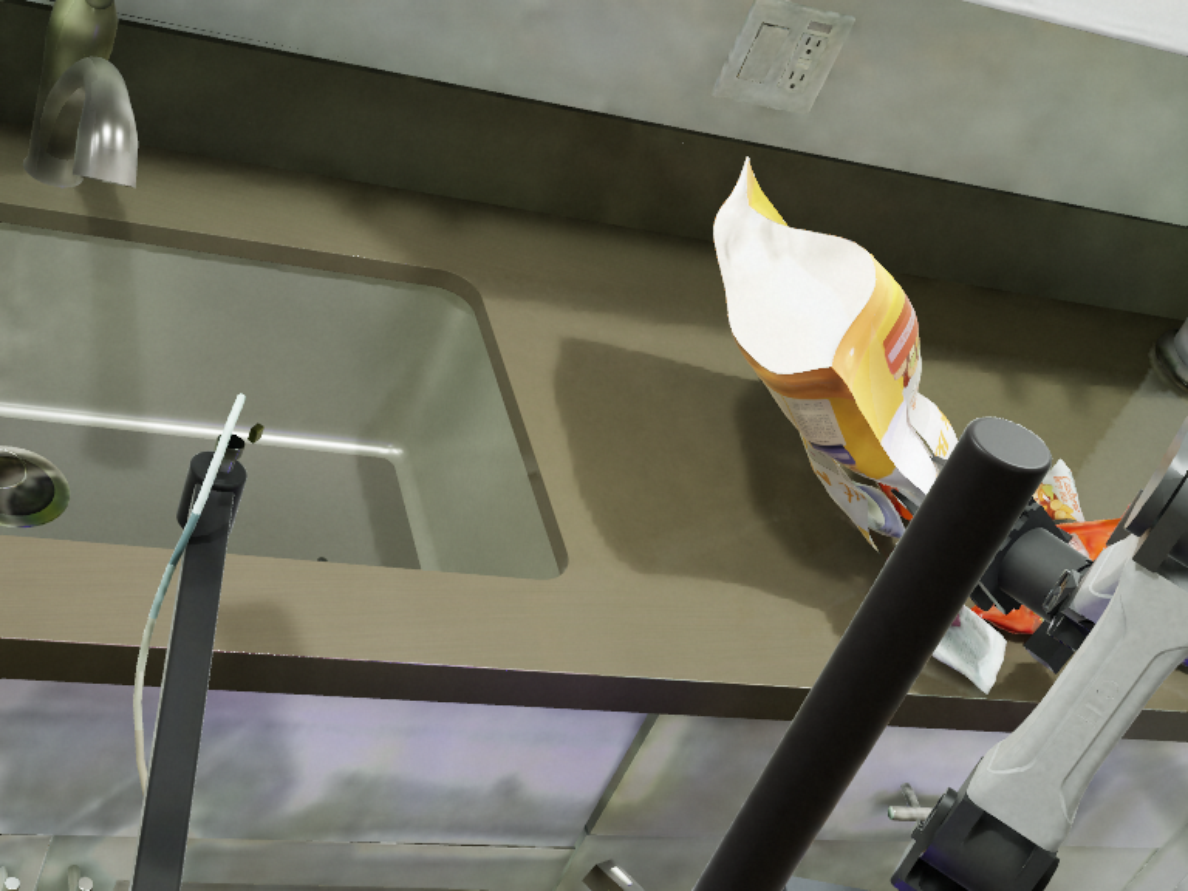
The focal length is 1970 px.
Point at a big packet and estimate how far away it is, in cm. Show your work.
Location: (848, 361)
Opposite edges: (764, 385), (907, 297)
Size in pixels = √((907 − 764)² + (385 − 297)²) = 168 px
Physical size ≈ 12.6 cm
Depth = focal length × physical size ÷ size in pixels = 1970 × 12.6 ÷ 168 = 147.8 cm
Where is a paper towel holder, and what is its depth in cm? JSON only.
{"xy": [1173, 372], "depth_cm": 212.1}
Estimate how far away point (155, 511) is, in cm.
172.6
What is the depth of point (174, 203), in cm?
169.6
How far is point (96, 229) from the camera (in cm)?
164.9
